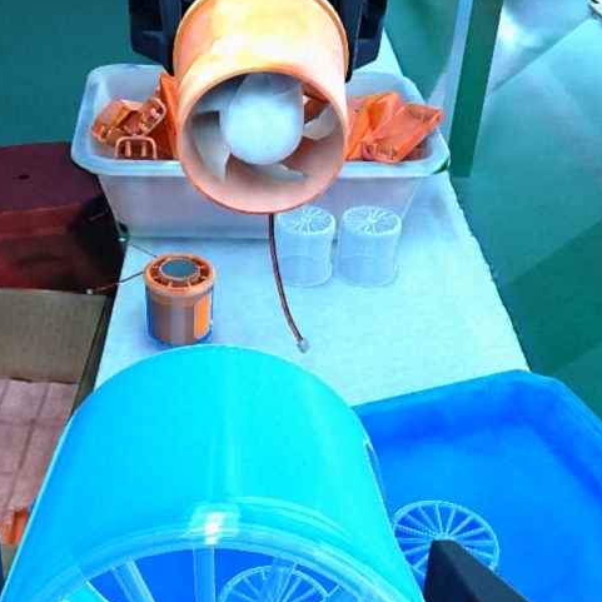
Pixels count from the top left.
In this photo, of point [143, 205] and point [215, 50], the more distant one is point [143, 205].
The range from the camera to the clear housing seen at [368, 253] is 0.82 meters.
The distance from the camera to point [409, 60] exceeds that to point [537, 454] by 0.81 meters.
